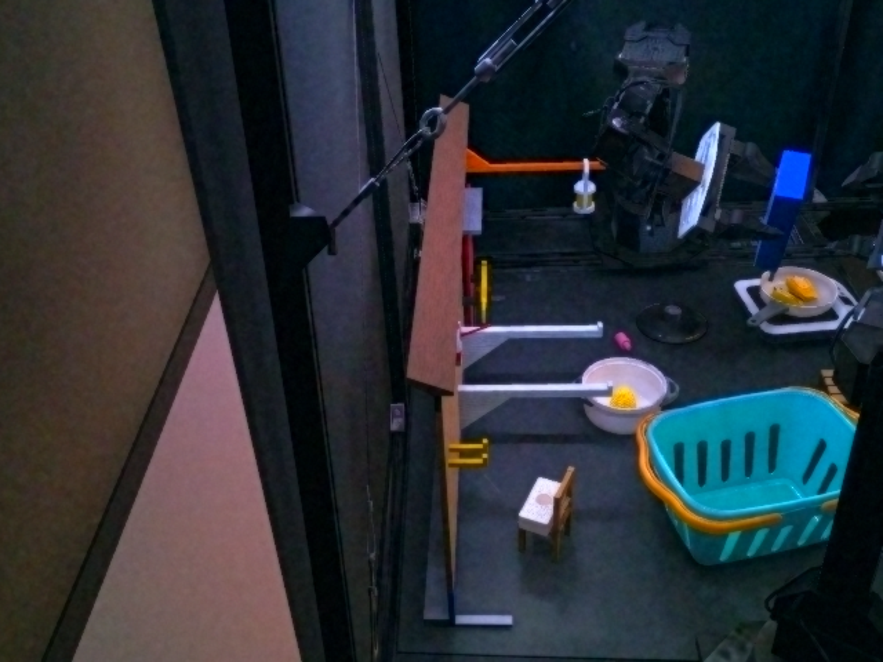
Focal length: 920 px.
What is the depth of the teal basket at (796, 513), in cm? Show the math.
Real size ≈ 19.3 cm
Opposite edges: (740, 395), (770, 554)
Size in the image = √((770 − 740)² + (554 − 395)²) = 162 px
Depth = focal length × real size ÷ size in the image = 920 × 19.3 ÷ 162 = 109.6 cm
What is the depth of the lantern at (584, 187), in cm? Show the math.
Real size ≈ 8.1 cm
Opposite edges: (584, 158), (584, 213)
Size in the image = 213 − 158 = 55 px
Depth = focal length × real size ÷ size in the image = 920 × 8.1 ÷ 55 = 135.5 cm
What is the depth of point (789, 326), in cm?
141.7
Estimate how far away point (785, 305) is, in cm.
141.4
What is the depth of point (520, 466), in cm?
124.0
